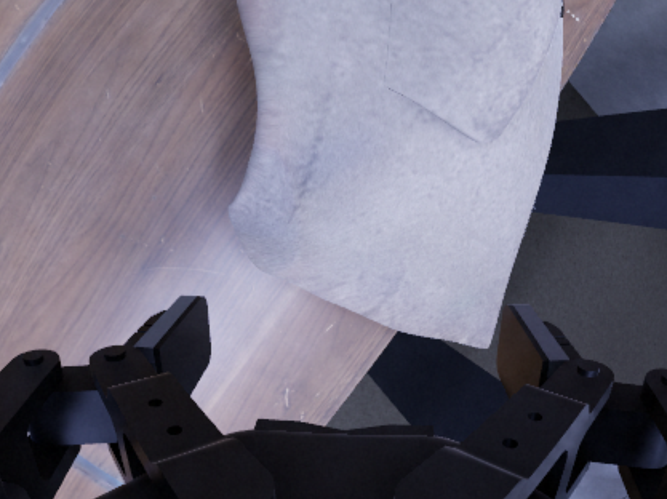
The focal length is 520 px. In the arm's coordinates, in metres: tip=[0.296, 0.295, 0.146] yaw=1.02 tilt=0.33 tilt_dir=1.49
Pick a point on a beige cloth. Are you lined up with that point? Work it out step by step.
Beige cloth: at (419, 18)
Where the gripper would land: (267, 236)
Error right in the picture ≈ 0.102 m
Error up in the picture ≈ 0.164 m
Picture right, in the arm's axes = (cos(yaw), sin(yaw)) = (cos(1.02), sin(1.02)) = (0.523, 0.852)
Picture up, in the arm's axes = (-sin(yaw), cos(yaw)) = (-0.852, 0.523)
Move = error right · picture right + error up · picture up = 0.102 · (0.523, 0.852) + 0.164 · (-0.852, 0.523) = (-0.086, 0.173) m
Target = tip + move = (0.296, 0.295) + (-0.086, 0.173) = (0.210, 0.468) m
Distance to move = √((-0.086)² + 0.173²) = 0.193 m
Lined up (within 0.02 m)? 0.193 ≥ 0.02, so no
